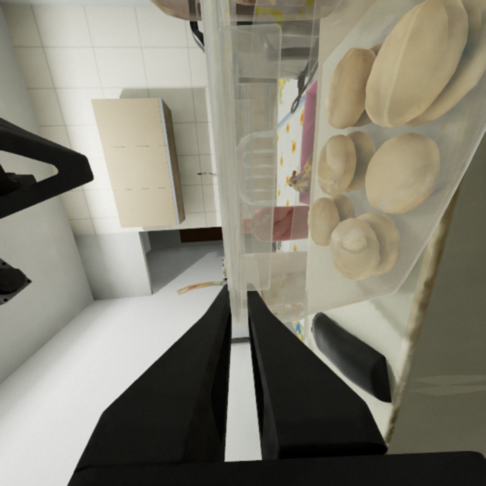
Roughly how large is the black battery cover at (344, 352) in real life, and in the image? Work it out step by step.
Actual size ≈ 9.2 cm
Endpoints: (311, 329), (389, 384)
Size in pixels = √((389 - 311)² + (384 - 329)²) = 95 px
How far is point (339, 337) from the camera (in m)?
0.179
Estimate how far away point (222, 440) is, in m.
0.072
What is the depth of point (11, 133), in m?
0.101
